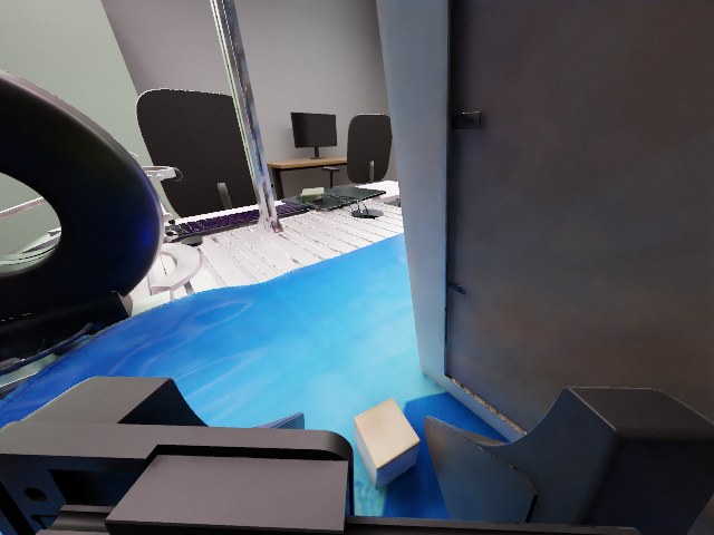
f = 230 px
how far the small wooden cube located at (391, 436) from point (276, 368)
Measure in cm. Tell me briefly.
Answer:
Approximately 12.3 centimeters.
Estimate the real-world distance between point (582, 323) and point (79, 146). Measure in cm. Tell me briefly.
Answer:
Roughly 36.7 centimeters.
Distance from camera: which is greater, the small wooden cube located at (391, 436) or point (276, 368)? Tell me briefly.
Answer:
That's point (276, 368).
Compute the norm of the vector from point (565, 338) to point (196, 332). Measure in cm. Tell me briefly.
Answer:
Close to 30.7 centimeters.
